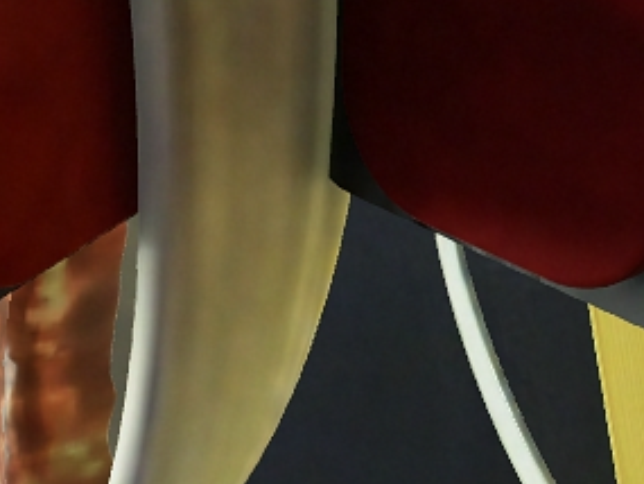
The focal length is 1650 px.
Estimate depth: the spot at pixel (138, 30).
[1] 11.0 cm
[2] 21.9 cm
[1]
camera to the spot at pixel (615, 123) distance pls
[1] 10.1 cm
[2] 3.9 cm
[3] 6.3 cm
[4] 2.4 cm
[1]
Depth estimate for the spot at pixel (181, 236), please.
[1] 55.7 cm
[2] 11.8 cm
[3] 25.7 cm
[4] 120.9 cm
[2]
